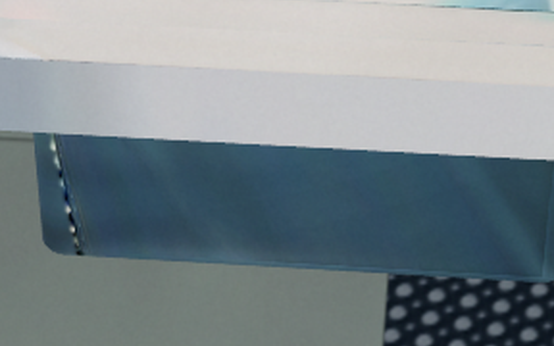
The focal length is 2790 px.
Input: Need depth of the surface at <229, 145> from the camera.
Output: 230 cm
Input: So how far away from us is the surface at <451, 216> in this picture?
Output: 234 cm
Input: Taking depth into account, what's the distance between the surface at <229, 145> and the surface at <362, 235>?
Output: 15 cm
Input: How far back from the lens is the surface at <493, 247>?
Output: 236 cm
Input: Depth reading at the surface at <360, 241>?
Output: 236 cm
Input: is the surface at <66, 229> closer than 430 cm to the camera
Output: Yes
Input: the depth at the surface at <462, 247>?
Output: 236 cm
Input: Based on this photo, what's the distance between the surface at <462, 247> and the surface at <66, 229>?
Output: 34 cm
